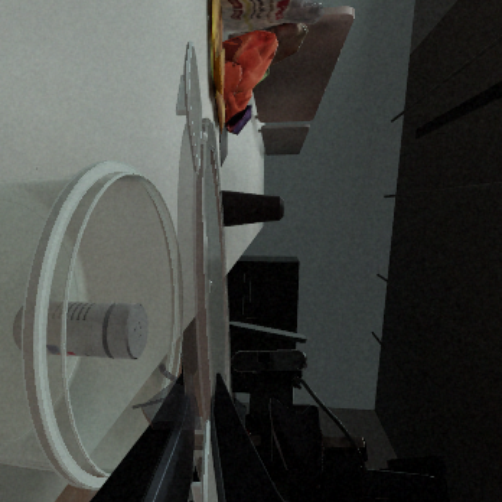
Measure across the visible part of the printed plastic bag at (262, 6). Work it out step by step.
Physical span ≈ 22.3 cm
Endpoints: (222, 7), (321, 5)
Apparent span = √((321 - 222)² + (7 - 5)²) = 99 px
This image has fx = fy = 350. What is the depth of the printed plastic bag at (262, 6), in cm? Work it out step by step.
Depth = focal length × physical span / apparent span = 350 × 22.3 / 99 = 78.8 cm
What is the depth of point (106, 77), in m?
0.293
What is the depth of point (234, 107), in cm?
87.3
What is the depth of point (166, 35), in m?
0.446
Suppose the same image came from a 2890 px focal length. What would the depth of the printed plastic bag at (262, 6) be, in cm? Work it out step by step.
Depth = focal length × physical span / apparent span = 2890 × 22.3 / 99 = 651.0 cm
